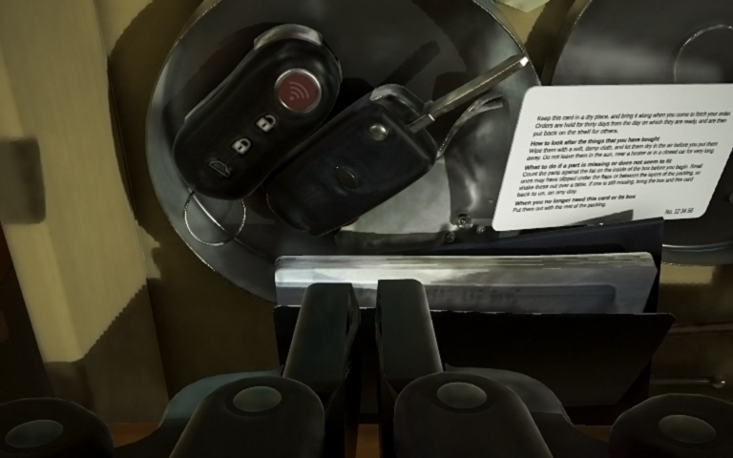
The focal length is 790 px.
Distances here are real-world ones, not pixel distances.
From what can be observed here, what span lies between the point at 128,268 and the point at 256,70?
9.3 cm

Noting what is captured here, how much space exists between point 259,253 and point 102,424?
0.764 ft

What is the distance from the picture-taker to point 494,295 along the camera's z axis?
26.2 cm

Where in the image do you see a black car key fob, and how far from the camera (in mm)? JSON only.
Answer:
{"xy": [236, 141], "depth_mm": 251}

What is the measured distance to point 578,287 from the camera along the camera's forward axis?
0.854ft

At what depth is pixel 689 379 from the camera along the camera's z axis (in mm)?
333

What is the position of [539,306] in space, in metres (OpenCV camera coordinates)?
(0.059, 0.026, 0.266)

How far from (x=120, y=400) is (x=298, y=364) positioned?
21.1 centimetres

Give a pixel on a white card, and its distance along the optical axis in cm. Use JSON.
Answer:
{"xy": [575, 179], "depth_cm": 25.8}

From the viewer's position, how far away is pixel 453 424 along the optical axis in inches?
2.61

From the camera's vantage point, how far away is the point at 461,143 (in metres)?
0.27

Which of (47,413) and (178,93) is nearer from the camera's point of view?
(47,413)

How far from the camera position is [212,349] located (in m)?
0.33

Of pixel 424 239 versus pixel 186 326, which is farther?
pixel 186 326

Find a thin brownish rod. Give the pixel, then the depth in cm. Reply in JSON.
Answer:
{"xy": [676, 328], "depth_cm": 31.6}

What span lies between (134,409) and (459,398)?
246 mm

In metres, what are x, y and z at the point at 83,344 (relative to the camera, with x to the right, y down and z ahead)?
(-0.086, 0.035, 0.239)

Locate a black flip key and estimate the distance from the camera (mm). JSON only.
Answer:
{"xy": [311, 182], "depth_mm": 261}

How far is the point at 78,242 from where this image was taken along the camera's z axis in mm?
234

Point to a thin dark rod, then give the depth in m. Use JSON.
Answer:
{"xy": [708, 380], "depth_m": 0.332}

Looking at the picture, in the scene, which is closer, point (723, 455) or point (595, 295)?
point (723, 455)

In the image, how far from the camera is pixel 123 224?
0.28 m
